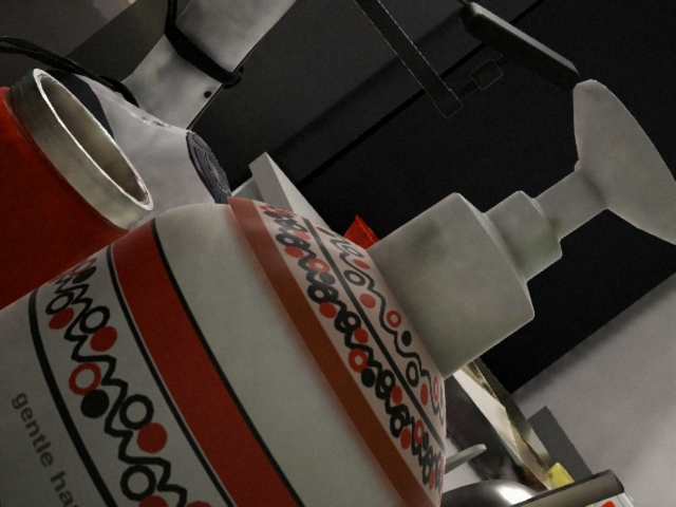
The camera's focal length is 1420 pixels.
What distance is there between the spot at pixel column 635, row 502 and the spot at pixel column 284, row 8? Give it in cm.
163.8 cm
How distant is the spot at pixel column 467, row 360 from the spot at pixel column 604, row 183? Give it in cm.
4.3 cm
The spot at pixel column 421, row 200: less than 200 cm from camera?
no
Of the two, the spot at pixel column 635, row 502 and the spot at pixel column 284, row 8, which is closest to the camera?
the spot at pixel column 284, row 8
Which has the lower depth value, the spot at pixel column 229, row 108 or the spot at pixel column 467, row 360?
the spot at pixel column 467, row 360
